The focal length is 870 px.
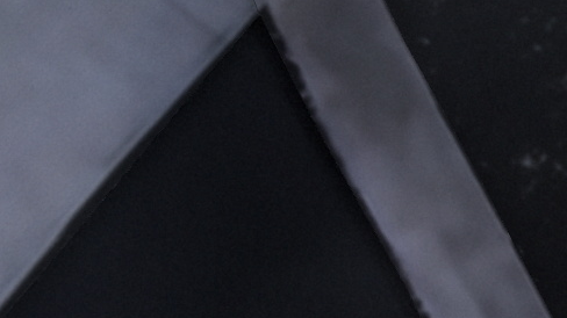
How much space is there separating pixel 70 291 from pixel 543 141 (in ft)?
0.479

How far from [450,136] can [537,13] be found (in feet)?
0.166

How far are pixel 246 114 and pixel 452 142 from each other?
0.202ft

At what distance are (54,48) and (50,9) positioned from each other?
1.3 centimetres

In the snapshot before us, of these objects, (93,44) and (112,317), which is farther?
(93,44)

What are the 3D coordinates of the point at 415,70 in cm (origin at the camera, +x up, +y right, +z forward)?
(2.7, 4.0, 26.2)

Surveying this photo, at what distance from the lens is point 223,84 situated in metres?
0.265

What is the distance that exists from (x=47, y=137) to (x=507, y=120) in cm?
13.8

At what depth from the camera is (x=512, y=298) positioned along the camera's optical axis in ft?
0.808

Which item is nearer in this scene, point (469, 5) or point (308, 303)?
point (308, 303)

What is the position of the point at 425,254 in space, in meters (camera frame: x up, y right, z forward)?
(-0.027, 0.041, 0.249)

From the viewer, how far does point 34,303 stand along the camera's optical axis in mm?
249

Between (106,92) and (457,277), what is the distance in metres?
0.117

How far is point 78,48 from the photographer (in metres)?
0.267

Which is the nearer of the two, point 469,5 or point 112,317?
point 112,317

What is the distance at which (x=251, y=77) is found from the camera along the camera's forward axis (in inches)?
10.44

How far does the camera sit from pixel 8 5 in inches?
10.69

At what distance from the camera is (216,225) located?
0.832ft

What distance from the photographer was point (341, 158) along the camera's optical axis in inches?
10.06

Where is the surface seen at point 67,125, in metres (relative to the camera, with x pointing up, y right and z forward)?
(0.010, -0.064, 0.261)

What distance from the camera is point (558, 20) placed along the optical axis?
10.68 inches
